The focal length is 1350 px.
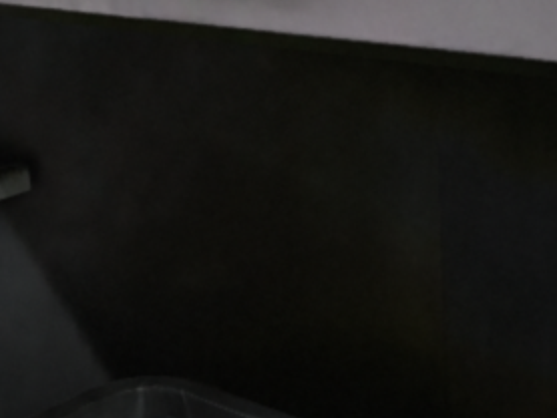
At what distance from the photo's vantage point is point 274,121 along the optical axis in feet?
3.568

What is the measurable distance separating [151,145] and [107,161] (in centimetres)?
4.4

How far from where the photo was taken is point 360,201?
119.5cm

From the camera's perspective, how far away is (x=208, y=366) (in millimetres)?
1075

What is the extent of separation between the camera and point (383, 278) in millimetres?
1241

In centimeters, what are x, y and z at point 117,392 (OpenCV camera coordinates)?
(-10.6, 12.1, 90.0)

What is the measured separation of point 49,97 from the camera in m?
0.906

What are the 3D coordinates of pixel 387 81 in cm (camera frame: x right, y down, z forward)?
(9.7, -11.4, 119.6)

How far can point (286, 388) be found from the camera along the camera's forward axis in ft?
3.795

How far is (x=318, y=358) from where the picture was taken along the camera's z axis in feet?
3.887

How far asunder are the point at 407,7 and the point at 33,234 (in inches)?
17.81

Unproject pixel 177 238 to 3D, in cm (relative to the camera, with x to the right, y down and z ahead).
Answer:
(-7.6, 2.2, 102.4)

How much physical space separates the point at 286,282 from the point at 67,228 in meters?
0.252

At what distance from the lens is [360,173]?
1189 millimetres

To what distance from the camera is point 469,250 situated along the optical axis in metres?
1.286
